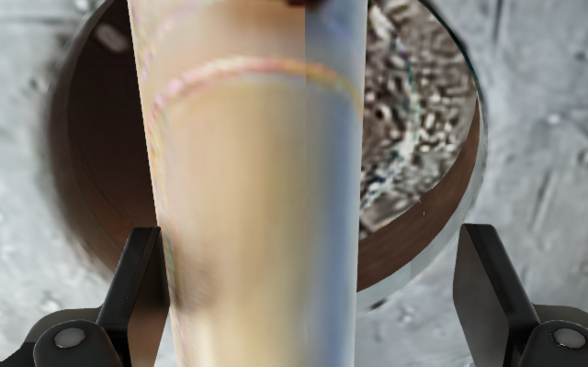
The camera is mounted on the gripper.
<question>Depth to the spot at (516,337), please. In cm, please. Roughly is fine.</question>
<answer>About 12 centimetres.</answer>
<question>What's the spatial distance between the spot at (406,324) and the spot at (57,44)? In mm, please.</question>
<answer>Approximately 127 millimetres.</answer>
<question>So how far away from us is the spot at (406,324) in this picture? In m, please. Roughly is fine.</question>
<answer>Its depth is about 0.20 metres.</answer>
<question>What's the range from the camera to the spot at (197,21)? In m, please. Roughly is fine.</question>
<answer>It's about 0.11 metres away.</answer>
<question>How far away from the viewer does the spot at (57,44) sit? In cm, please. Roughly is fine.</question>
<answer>Around 16 centimetres.</answer>
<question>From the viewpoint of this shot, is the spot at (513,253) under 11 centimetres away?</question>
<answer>no</answer>
